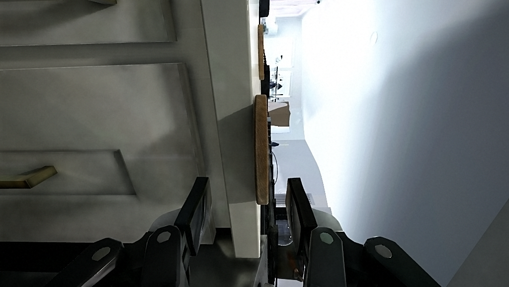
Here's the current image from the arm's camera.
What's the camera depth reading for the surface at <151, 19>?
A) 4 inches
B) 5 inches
B

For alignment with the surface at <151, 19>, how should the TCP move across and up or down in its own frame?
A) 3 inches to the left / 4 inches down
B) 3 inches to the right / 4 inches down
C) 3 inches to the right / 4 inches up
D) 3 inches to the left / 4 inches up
D

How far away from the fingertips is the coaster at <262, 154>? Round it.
1 inch.

